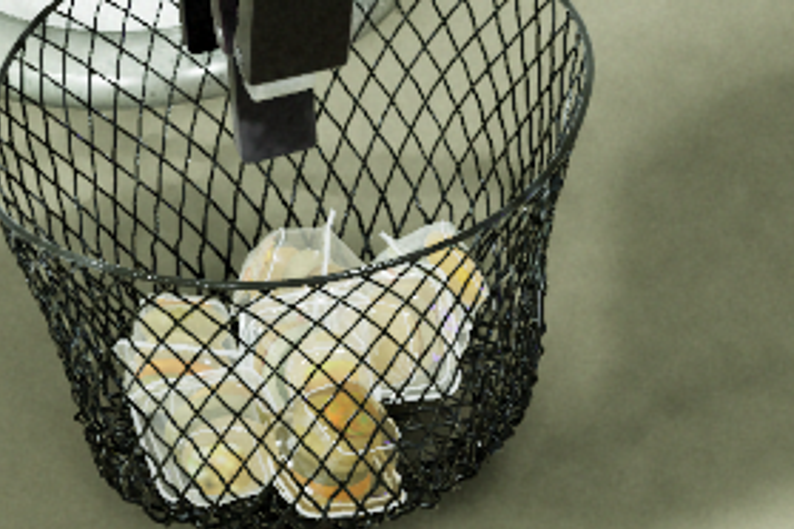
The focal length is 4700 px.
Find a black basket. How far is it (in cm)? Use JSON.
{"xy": [533, 257], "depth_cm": 131.8}
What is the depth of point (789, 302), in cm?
141.1
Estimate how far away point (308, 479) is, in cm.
130.1
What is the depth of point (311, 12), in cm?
117.3
